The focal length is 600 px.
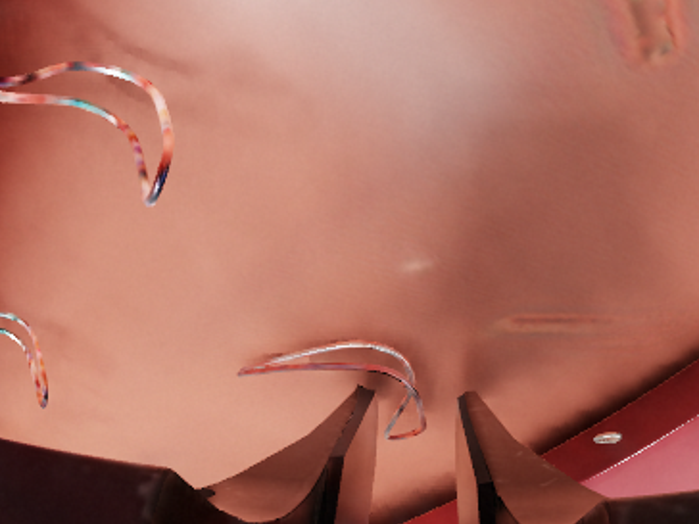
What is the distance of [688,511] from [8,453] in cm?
4.4

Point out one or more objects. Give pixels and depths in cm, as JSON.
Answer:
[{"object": "hook", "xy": [264, 365], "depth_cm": 14.5}]

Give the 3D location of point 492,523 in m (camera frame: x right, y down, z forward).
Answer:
(0.020, 0.039, 0.080)

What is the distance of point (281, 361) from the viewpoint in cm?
14.3

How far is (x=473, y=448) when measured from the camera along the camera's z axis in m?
0.099

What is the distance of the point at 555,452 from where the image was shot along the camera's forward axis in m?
0.152

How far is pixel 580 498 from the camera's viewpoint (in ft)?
0.235

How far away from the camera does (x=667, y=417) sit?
0.420 feet

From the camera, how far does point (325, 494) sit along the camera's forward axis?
0.090 m

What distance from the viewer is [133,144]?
92mm

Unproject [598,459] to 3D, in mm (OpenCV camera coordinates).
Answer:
(62, 52, 139)

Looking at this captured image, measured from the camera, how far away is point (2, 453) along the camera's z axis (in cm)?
3.6
